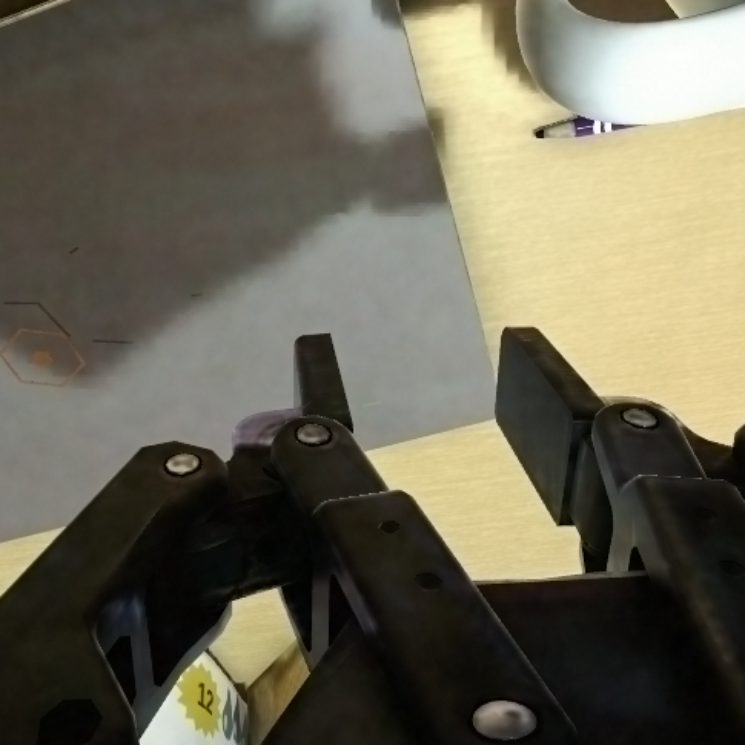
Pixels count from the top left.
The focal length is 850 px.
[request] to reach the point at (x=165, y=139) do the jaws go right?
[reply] No
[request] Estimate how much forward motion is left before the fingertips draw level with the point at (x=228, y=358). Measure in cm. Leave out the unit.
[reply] 16.5
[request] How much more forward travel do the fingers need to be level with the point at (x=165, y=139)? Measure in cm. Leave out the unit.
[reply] 13.4
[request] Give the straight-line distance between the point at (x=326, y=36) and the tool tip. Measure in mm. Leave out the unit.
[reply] 135
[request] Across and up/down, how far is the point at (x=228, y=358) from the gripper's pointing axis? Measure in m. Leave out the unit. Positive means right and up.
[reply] (-0.040, -0.073)
